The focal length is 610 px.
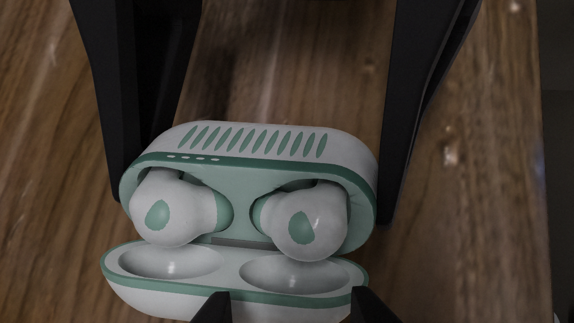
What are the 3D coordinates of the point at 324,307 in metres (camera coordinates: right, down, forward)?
(0.007, 0.029, 0.121)

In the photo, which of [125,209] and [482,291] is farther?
[482,291]

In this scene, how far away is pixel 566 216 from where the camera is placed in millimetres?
1097

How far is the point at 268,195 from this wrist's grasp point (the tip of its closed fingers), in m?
0.031

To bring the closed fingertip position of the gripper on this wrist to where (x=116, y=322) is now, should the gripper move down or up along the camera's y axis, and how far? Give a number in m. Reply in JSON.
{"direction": "down", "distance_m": 0.029}

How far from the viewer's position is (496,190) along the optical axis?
0.225m

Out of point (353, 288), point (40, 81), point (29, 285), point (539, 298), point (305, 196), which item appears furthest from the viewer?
point (40, 81)

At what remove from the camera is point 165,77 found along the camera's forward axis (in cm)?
17.4

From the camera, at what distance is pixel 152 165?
13.9 centimetres

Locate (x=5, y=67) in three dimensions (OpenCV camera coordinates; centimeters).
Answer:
(-13.2, -4.4, 28.6)

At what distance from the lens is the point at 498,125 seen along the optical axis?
0.776 ft

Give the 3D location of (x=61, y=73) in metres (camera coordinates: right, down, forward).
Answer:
(-0.103, -0.040, 0.280)

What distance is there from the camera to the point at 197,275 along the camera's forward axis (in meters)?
0.146

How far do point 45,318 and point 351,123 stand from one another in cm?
13.8

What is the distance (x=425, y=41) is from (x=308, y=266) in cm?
5.6

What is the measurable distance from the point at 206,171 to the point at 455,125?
133mm

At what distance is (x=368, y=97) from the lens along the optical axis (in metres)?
0.250

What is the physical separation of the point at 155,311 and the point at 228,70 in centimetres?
15.3

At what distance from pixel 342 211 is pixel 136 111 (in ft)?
0.194

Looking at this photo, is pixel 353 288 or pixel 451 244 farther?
pixel 451 244

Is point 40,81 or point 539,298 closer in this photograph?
point 539,298

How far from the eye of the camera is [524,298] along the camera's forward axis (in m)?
0.206

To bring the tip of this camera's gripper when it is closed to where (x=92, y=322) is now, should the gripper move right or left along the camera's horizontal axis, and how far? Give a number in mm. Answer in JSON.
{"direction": "left", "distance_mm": 72}

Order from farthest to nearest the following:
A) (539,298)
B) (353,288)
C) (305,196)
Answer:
1. (539,298)
2. (305,196)
3. (353,288)

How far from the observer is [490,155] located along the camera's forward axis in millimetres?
231

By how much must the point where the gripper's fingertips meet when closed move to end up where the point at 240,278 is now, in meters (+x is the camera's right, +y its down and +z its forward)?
(-0.011, -0.004, 0.014)
